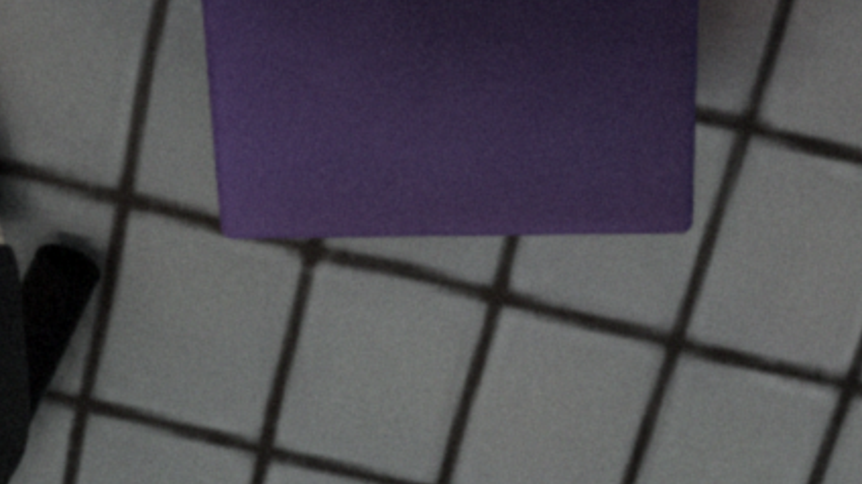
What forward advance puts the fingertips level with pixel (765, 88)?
~14.5 cm
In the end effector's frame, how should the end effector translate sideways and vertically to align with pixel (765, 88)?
5.3 cm right, 1.6 cm down
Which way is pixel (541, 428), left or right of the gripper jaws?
Right
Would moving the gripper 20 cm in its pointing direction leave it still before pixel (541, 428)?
No
